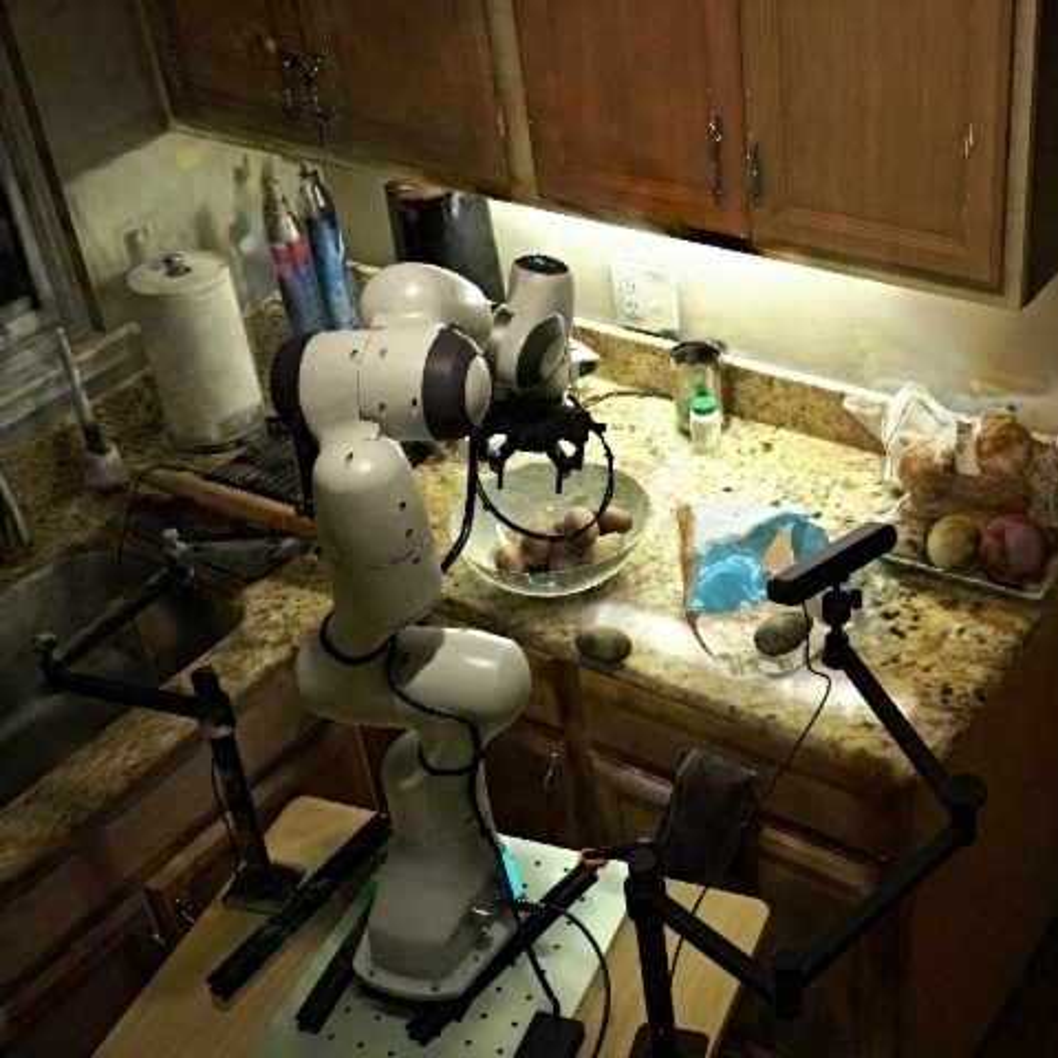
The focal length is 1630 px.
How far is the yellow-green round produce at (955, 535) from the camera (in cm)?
228.8
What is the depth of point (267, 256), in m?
2.960
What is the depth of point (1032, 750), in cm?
255.5
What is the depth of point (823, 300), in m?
2.547
